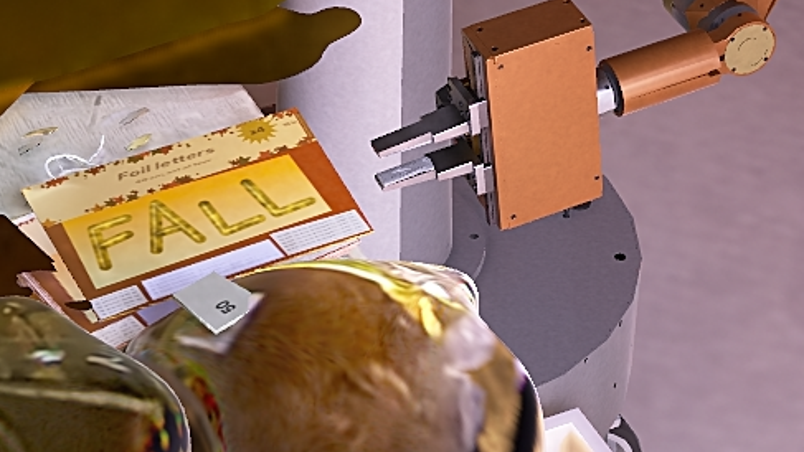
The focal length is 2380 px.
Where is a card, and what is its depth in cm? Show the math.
Location: (248, 226)
Opposite edges: (59, 256), (333, 166)
Size in pixels = √((333 − 59)² + (256 − 166)²) = 288 px
Actual size ≈ 20.1 cm
Depth = focal length × actual size / size in pixels = 2380 × 20.1 / 288 = 166.1 cm
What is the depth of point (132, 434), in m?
1.381
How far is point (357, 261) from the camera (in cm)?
154.6
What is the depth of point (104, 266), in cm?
159.3
